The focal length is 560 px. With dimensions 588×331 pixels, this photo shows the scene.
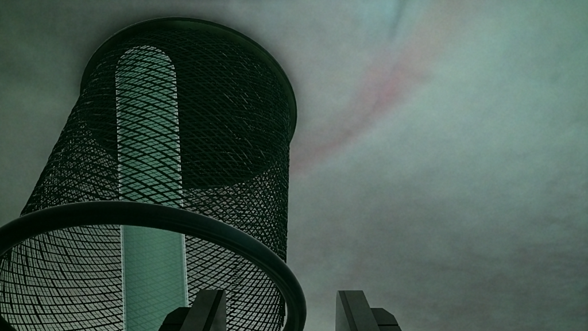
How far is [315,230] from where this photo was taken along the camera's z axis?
0.279 m

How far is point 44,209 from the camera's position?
0.126m

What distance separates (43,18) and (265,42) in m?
0.078

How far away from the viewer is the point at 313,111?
22.6 cm

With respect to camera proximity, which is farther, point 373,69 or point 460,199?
point 460,199

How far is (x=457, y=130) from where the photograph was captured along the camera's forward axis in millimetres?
234

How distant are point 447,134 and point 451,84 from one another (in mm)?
26

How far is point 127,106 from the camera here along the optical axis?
0.529 ft

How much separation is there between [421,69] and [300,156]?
0.064m

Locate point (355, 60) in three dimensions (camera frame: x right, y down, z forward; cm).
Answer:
(2.3, -3.9, 20.9)

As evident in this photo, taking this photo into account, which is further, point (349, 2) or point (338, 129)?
point (338, 129)

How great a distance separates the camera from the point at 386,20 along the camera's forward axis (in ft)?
0.649

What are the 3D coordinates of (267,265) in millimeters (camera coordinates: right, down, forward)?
(-7, 24, 137)

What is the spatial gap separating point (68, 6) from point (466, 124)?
6.27 inches

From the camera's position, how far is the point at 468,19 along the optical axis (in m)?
0.198

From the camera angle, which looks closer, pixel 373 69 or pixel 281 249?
pixel 281 249

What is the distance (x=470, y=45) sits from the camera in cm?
20.5
